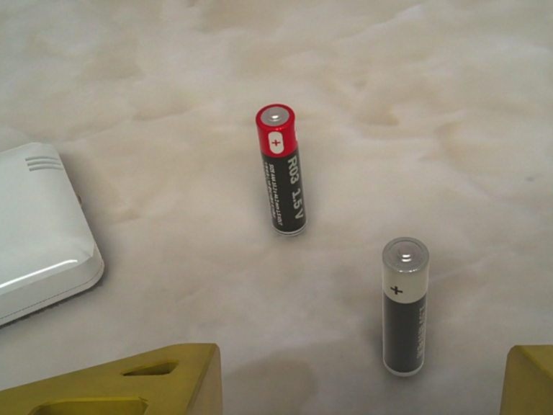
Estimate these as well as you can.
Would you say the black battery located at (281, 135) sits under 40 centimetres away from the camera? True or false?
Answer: True.
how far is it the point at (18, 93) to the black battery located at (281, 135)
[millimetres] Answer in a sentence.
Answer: The 3D distance between the point at (18, 93) and the black battery located at (281, 135) comes to 128 millimetres.
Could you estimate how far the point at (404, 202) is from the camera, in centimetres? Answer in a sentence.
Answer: The point at (404, 202) sits 24.5 centimetres from the camera.
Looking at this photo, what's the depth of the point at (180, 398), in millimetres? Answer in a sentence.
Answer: The camera is separated from the point at (180, 398) by 81 millimetres.
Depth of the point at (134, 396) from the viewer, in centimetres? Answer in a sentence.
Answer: Looking through the camera, the point at (134, 396) is about 8.2 centimetres away.
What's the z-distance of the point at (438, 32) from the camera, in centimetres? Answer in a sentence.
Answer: The point at (438, 32) appears at a camera distance of 29.7 centimetres.
